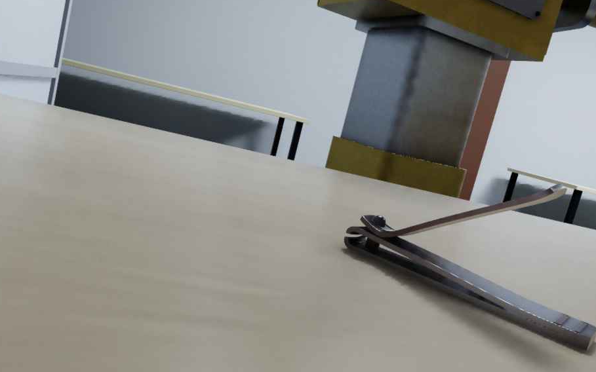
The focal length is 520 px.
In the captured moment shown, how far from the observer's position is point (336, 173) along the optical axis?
0.347 m

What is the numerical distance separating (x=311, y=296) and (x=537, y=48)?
78.5 centimetres

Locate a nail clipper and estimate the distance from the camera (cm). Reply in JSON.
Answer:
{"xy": [497, 300], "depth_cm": 12.1}

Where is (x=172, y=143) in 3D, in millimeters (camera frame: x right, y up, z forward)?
(-70, 24, 292)

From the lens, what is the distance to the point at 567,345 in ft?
0.365

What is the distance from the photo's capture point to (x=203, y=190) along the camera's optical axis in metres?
0.180

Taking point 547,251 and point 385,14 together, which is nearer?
point 547,251

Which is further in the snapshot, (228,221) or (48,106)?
(48,106)

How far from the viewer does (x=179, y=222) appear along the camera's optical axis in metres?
0.132

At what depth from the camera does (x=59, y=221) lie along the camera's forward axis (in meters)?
0.109

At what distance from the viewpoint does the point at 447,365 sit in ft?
0.281

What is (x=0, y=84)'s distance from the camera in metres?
1.277

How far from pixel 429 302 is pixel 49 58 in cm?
174.9

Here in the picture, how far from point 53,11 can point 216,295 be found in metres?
1.715

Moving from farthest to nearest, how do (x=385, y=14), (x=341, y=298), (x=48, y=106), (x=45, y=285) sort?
(x=385, y=14), (x=48, y=106), (x=341, y=298), (x=45, y=285)

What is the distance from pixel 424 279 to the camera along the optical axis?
0.435ft

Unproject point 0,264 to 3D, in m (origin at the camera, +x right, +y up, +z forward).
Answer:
(-0.047, -0.012, 0.082)

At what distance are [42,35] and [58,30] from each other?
0.462ft
